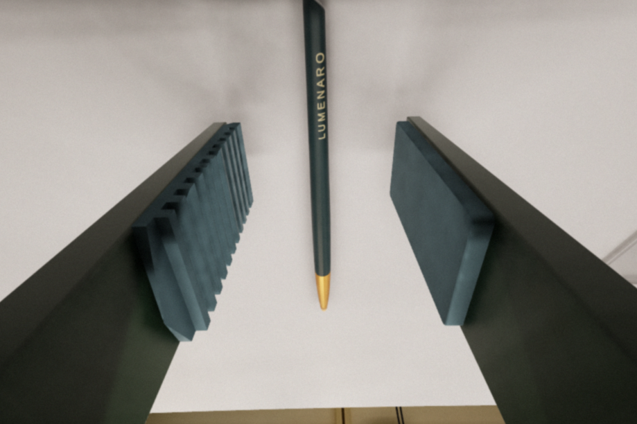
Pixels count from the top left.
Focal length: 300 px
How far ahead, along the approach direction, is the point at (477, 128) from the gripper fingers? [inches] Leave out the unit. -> 0.5
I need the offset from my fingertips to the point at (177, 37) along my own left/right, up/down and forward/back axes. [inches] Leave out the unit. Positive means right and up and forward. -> (-1.4, 1.2, 0.3)
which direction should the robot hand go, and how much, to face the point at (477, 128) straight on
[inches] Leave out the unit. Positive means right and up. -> (2.0, 0.2)
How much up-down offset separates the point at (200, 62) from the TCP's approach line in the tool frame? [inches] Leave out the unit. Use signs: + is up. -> 1.0
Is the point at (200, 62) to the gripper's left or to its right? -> left
